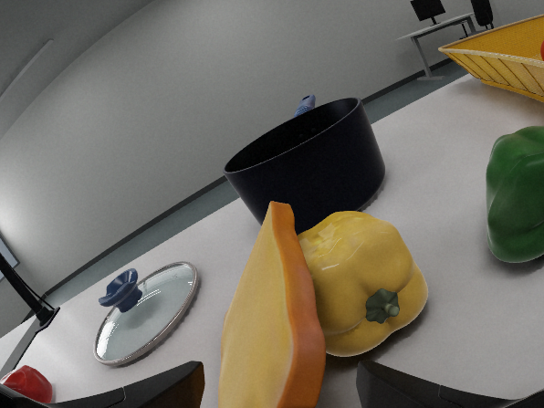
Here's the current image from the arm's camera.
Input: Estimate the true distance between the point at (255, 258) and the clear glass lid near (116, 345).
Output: 205 millimeters
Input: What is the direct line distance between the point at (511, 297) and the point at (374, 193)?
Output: 175 millimeters
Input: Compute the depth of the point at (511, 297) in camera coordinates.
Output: 113 millimeters
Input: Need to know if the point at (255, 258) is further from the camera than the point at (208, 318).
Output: no
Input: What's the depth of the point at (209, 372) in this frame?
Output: 185 millimeters
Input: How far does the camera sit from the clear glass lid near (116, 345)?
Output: 248 millimeters
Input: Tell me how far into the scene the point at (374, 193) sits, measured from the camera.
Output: 274 millimeters
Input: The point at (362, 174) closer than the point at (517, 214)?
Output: no
